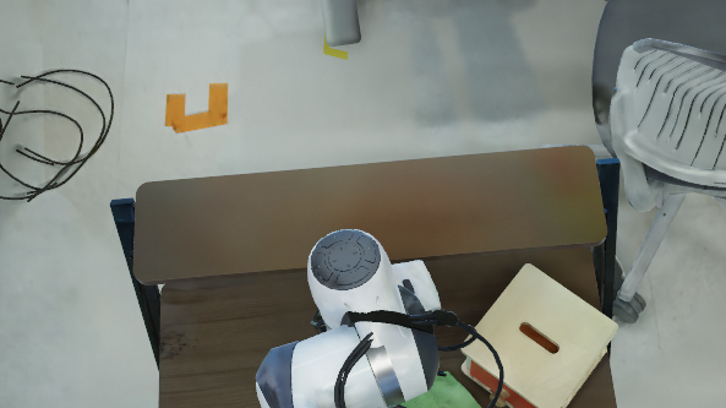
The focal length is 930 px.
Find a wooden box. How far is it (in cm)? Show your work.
Location: (582, 330)
Edge pixels: (486, 313), (582, 383)
Apparent size = sqrt((582 - 486)^2 + (383 - 313)^2) = 119 px
Real size ≈ 15.2 cm
Depth = focal length * real size / apparent size = 930 * 15.2 / 119 = 118.8 cm
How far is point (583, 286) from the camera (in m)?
1.338
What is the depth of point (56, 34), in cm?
235.2
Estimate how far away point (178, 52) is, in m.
2.326
